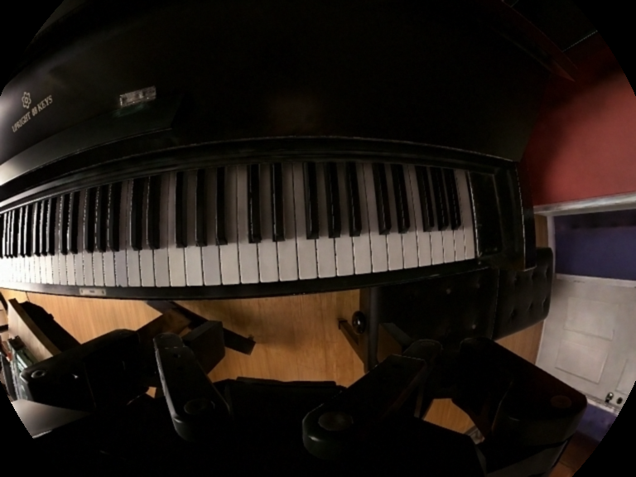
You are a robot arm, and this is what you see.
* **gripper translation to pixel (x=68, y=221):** 38.7 centimeters to the left, then 9.0 centimeters up, then 9.3 centimeters forward
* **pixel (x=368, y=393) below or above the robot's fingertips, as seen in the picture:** below
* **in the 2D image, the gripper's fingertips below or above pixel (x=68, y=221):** below
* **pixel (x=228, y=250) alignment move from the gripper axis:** 9.8 centimeters to the left, then 5.2 centimeters up
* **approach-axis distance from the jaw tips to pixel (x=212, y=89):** 2.6 centimeters
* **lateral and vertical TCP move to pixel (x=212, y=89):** 8.5 centimeters to the left, then 19.2 centimeters up
